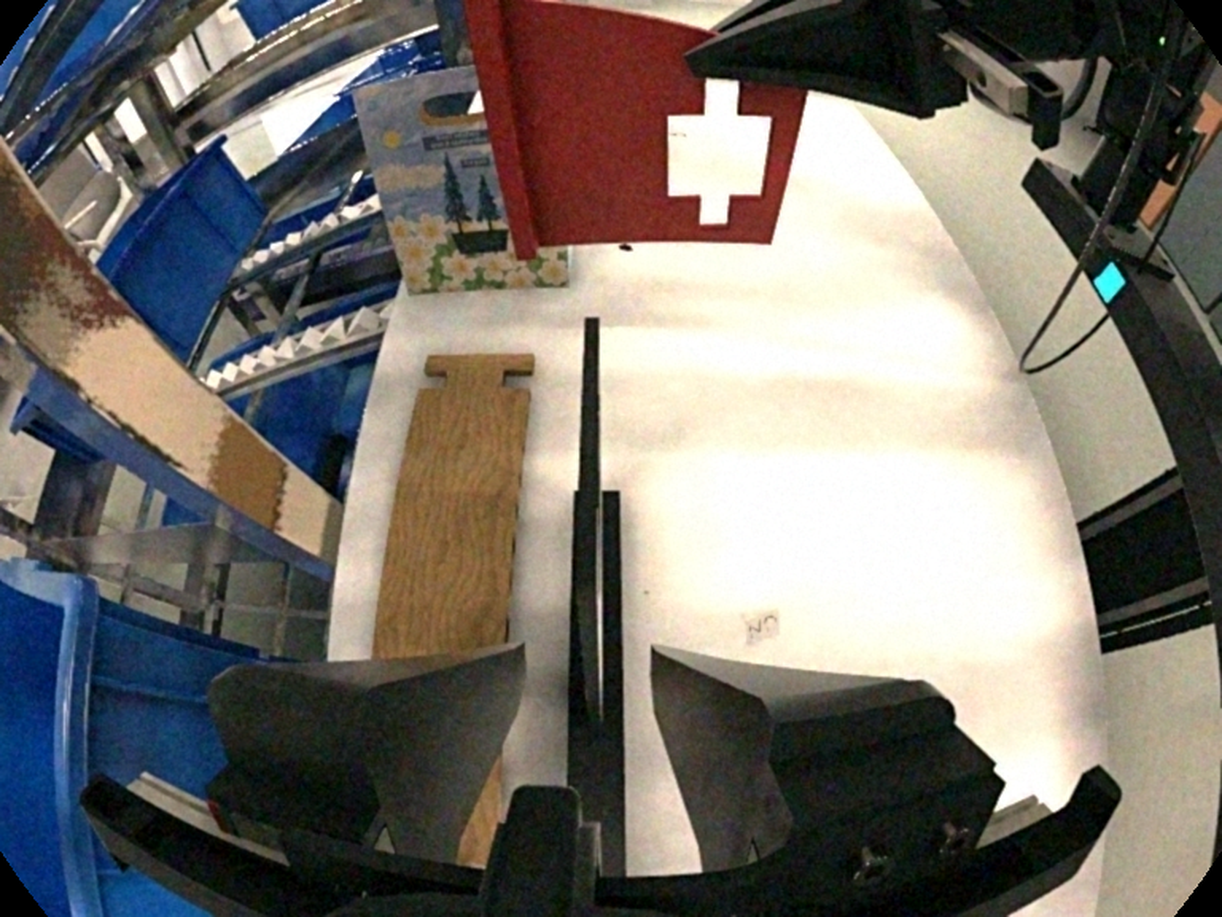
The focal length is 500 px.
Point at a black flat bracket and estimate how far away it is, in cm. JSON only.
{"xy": [591, 640], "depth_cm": 13.0}
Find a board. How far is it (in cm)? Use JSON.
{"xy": [468, 513], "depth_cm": 25.3}
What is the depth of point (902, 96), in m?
0.122
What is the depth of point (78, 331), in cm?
8.6
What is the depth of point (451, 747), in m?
0.078
